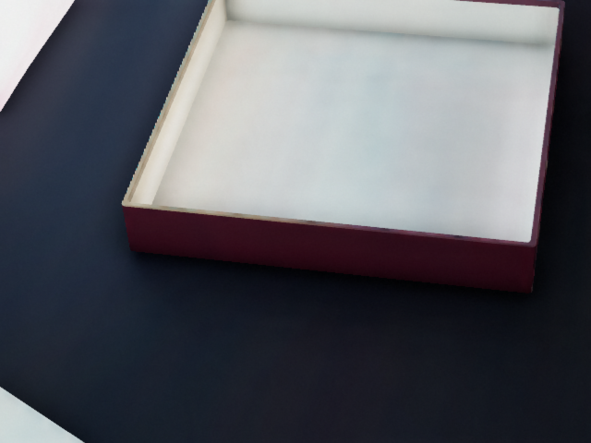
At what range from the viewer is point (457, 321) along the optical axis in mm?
415

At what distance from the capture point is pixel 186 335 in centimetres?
41.7

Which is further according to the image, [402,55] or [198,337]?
[402,55]

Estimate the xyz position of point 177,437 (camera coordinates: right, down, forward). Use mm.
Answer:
(-32, 58, 390)

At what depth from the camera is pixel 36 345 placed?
41.7 centimetres

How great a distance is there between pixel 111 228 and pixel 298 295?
0.067 metres

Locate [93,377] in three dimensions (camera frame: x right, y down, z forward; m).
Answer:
(-0.057, 0.044, 0.407)

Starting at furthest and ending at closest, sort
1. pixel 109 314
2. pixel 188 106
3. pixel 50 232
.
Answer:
pixel 188 106 > pixel 50 232 > pixel 109 314

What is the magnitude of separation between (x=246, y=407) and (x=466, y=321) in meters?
0.069

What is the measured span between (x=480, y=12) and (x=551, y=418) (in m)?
0.170

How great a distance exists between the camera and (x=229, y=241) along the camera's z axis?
1.412 feet

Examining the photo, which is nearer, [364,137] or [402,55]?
[364,137]

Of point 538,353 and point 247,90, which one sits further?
point 247,90

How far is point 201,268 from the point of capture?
1.433ft

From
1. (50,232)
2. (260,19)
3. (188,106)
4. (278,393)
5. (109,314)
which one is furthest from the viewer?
(260,19)

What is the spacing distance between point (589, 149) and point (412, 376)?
113 mm

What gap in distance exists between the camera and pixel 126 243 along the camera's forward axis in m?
0.447

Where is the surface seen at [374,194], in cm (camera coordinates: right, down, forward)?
(2.5, -0.9, 45.3)

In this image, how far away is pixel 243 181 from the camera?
46.1cm

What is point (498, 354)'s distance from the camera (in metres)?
0.405

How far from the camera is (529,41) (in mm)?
506

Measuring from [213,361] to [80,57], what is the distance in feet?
0.517

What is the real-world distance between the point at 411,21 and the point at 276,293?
133 millimetres
